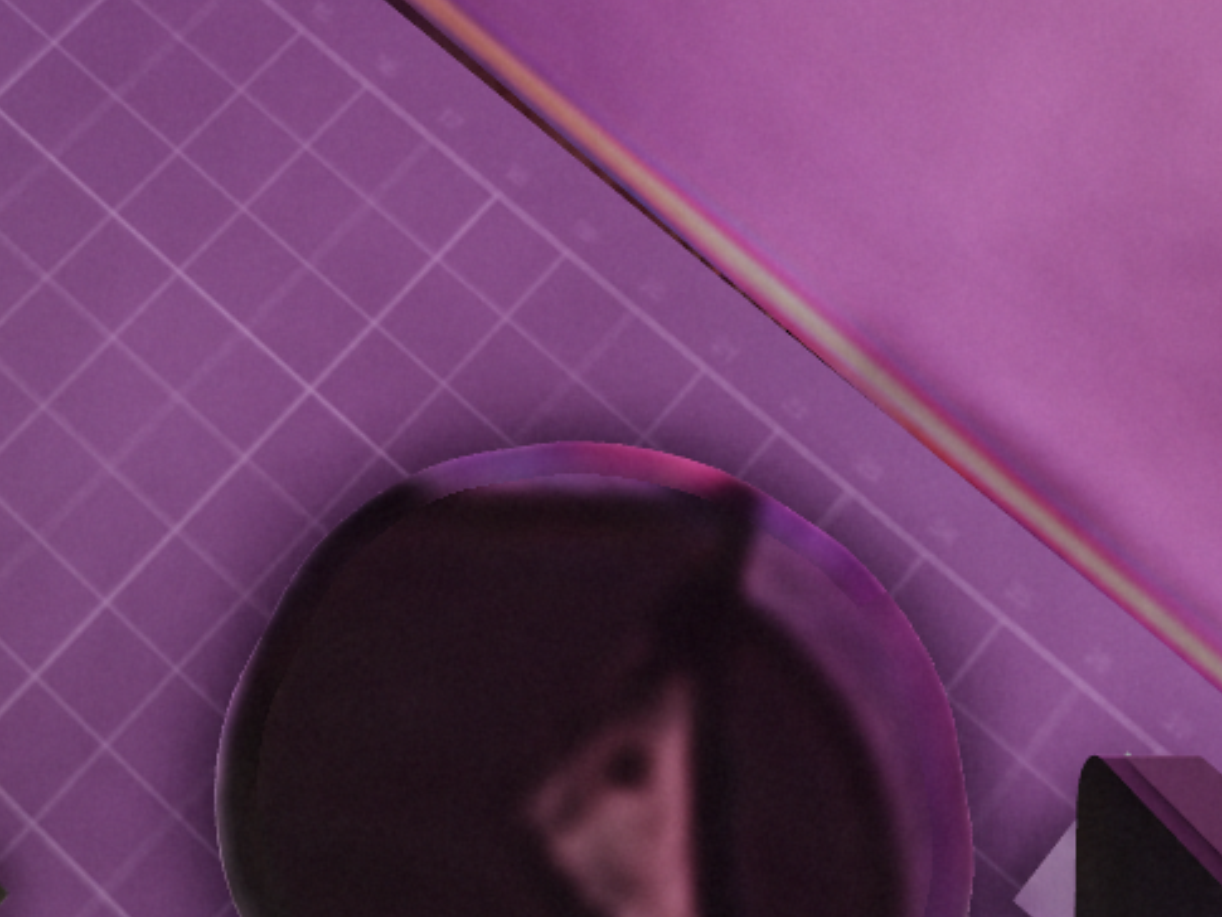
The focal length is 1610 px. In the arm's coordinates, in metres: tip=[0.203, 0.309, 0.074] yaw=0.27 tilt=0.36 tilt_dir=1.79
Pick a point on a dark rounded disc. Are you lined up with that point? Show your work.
Dark rounded disc: at (472, 820)
Spot straight below the gripper: (465, 844)
Gap right in the picture: about 0.001 m
Gap up in the picture: about 0.002 m
Picture right, in the arm's axes = (cos(yaw), sin(yaw)) = (cos(0.27), sin(0.27)) = (0.964, 0.267)
Picture up, in the arm's axes = (-sin(yaw), cos(yaw)) = (-0.267, 0.964)
Move = gap right * picture right + gap up * picture up = 0.001 * (0.964, 0.267) + 0.002 * (-0.267, 0.964) = (0.000, 0.002) m
Target = tip + move = (0.203, 0.309) + (0.000, 0.002) = (0.203, 0.311) m
Distance to move = sqrt(0.000^2 + 0.002^2) = 0.002 m
Lined up (within 0.02 m)? 0.002 < 0.02, so yes
